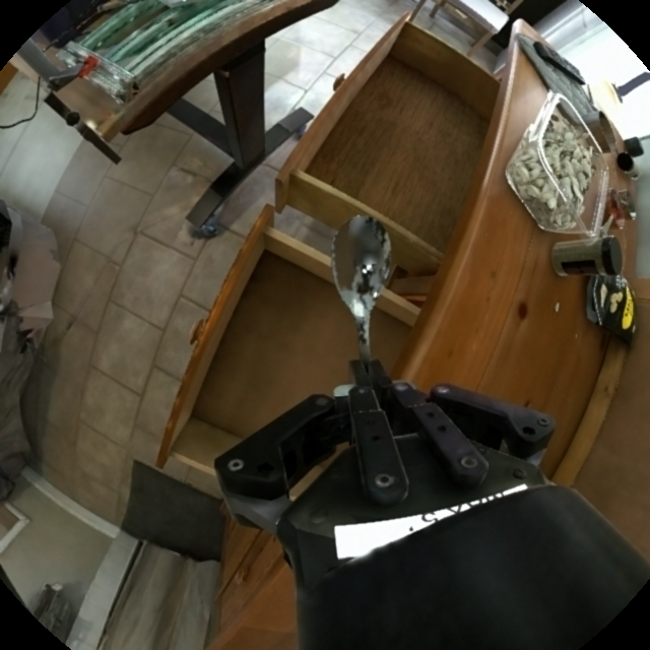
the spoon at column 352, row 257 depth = 15 cm
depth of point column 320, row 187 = 34 cm
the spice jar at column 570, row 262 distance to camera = 24 cm
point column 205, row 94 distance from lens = 91 cm
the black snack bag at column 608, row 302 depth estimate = 28 cm
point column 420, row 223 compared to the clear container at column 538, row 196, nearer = the clear container at column 538, row 196
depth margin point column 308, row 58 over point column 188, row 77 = 66 cm
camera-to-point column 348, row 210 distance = 37 cm
